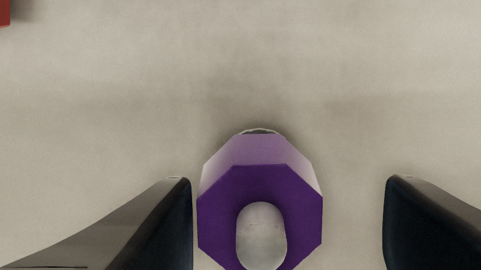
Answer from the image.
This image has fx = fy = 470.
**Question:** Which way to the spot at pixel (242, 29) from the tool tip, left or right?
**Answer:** left

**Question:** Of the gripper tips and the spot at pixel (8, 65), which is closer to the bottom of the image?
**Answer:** the gripper tips

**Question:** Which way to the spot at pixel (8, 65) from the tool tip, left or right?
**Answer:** left

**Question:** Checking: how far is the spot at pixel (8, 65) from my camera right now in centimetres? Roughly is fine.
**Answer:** 11

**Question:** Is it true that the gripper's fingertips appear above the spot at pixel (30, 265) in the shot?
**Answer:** yes

